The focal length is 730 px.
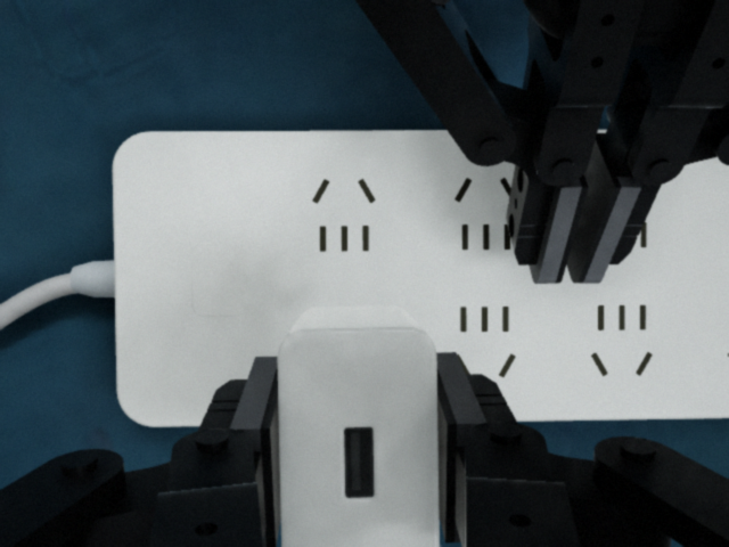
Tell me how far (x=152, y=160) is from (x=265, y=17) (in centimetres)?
6.7

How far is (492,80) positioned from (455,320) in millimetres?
79

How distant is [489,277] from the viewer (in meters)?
0.226

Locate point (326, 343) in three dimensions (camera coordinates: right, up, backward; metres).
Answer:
(-0.007, -0.012, -0.130)

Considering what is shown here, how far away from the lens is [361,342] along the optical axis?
13.0 centimetres

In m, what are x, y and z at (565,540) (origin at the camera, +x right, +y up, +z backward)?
(0.022, -0.029, -0.079)

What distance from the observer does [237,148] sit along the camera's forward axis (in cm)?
22.3

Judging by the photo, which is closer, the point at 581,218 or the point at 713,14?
the point at 713,14

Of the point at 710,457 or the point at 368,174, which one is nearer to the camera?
the point at 368,174

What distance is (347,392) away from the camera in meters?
0.130

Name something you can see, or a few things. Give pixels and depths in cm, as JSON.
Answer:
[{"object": "white adapter", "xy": [336, 474], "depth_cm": 13.1}]

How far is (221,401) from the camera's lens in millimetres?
140

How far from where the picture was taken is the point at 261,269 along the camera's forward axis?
224mm

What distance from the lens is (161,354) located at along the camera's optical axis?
0.736 feet

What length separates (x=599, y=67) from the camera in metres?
0.147

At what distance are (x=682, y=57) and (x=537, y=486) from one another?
102mm

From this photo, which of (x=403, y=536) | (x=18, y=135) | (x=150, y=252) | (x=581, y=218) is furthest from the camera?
(x=18, y=135)

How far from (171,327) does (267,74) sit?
0.303 feet
